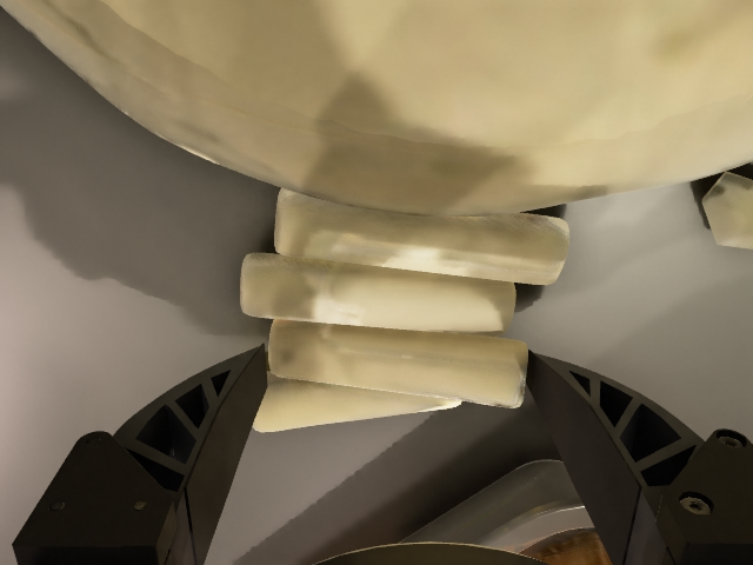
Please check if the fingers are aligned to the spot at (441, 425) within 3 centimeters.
no
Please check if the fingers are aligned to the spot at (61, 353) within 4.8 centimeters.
no
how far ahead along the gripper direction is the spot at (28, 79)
0.6 centimeters
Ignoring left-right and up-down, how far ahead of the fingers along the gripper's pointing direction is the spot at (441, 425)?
2.9 centimeters
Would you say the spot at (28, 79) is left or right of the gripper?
left
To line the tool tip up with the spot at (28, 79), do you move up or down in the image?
up
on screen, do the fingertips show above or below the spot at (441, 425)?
above
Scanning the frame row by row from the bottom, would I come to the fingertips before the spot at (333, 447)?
no
